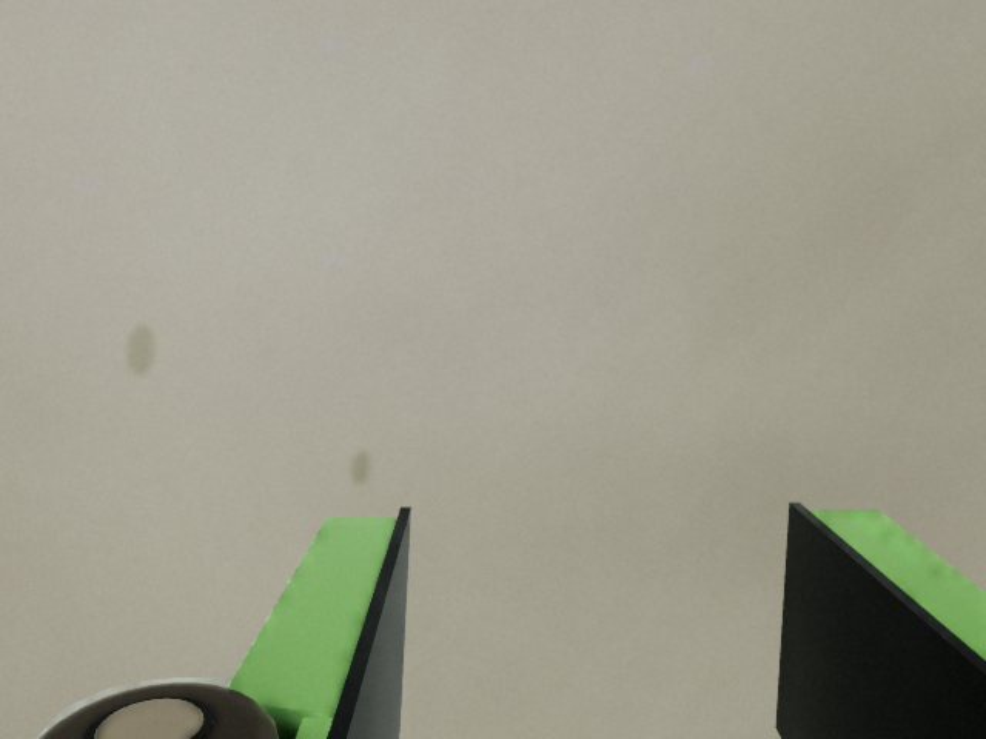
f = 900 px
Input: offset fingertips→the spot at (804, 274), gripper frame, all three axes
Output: 64 millimeters to the right, then 29 millimeters up, then 130 millimeters forward
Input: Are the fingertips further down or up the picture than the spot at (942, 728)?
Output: up
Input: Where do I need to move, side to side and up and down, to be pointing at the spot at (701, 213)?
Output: 39 millimeters to the right, then 43 millimeters up
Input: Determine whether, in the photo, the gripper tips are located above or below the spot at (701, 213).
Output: below
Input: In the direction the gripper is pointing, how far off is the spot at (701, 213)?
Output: about 131 millimeters
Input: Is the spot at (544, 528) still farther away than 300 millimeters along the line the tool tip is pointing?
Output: no
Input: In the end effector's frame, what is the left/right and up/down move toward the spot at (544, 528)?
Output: 3 millimeters to the right, then 34 millimeters down
